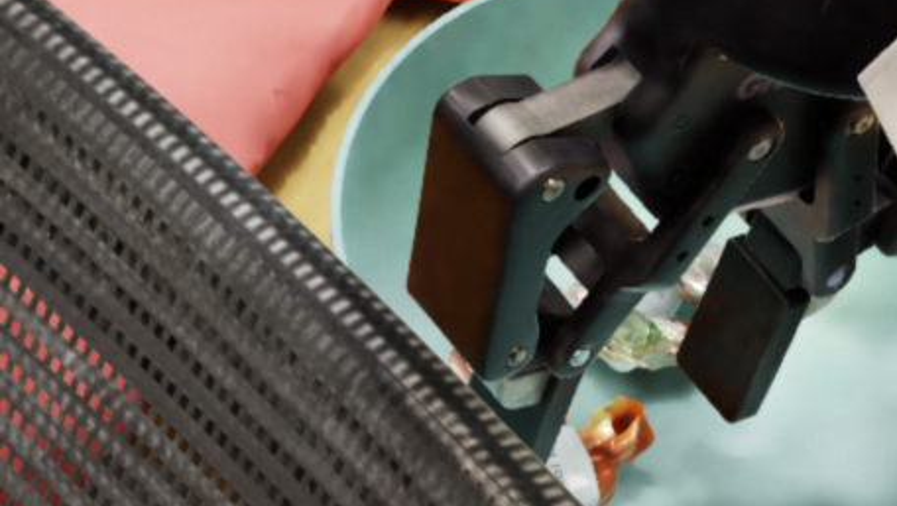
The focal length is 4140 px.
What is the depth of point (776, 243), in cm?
84.9
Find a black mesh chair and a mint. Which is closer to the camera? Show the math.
Black mesh chair: at (408, 503), depth ≈ 67.6 cm
Mint: at (624, 341), depth ≈ 89.6 cm
Depths: 67.6 < 89.6
Closer: black mesh chair
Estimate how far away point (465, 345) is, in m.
0.788
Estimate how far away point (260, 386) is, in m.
0.702
